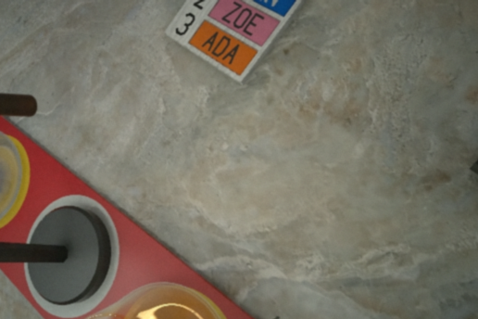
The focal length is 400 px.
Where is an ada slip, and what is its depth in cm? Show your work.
Position in the image: (229, 52)
Edge pixels: (215, 60), (230, 36)
Size in the image = √((230 − 215)² + (60 − 36)²) = 28 px
True size ≈ 2.3 cm
Depth = focal length × true size / size in the image = 400 × 2.3 / 28 = 32.9 cm
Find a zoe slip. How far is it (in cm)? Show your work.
Position in the image: (252, 21)
Edge pixels: (236, 32), (251, 7)
Size in the image = √((251 − 236)² + (32 − 7)²) = 29 px
True size ≈ 2.4 cm
Depth = focal length × true size / size in the image = 400 × 2.4 / 29 = 33.1 cm
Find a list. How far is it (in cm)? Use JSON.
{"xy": [198, 11], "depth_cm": 35.4}
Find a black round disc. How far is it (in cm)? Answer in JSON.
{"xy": [73, 252], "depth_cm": 35.1}
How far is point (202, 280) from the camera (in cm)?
31.1
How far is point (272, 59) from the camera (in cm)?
32.4
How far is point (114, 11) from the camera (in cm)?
40.7
